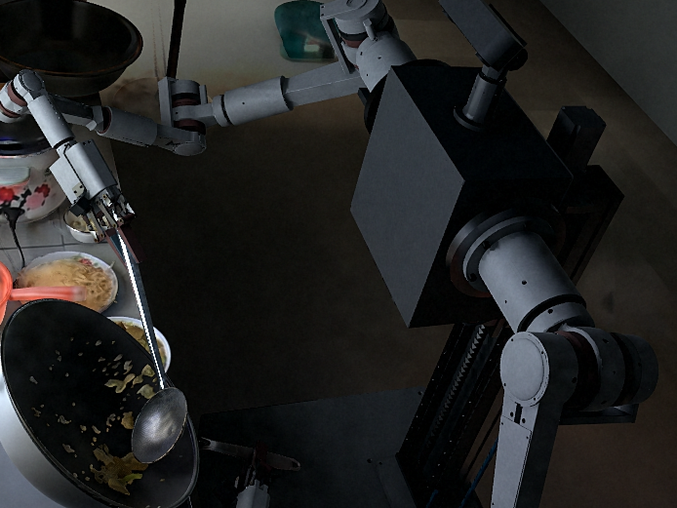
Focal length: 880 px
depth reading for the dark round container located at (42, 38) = 2.31 metres
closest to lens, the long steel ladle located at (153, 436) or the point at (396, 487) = The long steel ladle located at (153, 436)
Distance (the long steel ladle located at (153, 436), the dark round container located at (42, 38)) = 1.38 metres
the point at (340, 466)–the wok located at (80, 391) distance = 0.75 metres
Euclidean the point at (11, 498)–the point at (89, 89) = 1.17 metres
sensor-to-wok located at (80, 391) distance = 1.36 metres
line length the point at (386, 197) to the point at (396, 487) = 0.84 metres
